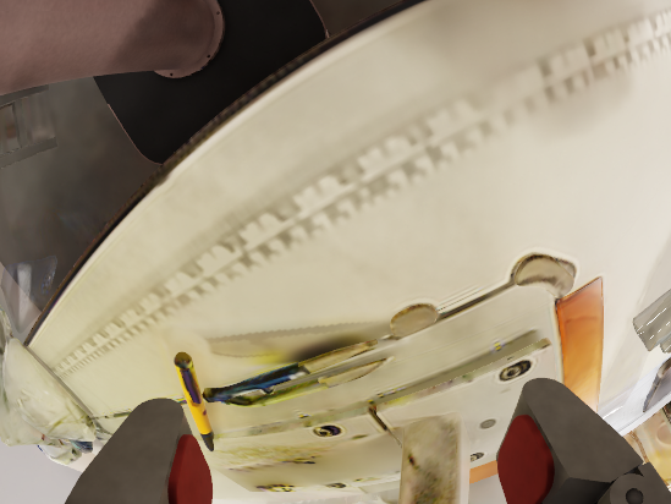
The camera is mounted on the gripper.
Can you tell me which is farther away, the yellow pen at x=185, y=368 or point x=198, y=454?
The yellow pen at x=185, y=368
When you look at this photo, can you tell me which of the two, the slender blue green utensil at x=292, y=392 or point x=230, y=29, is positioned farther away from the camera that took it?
Point x=230, y=29
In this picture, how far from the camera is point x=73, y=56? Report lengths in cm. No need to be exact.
~18 cm
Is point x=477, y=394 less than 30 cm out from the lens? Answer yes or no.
Yes
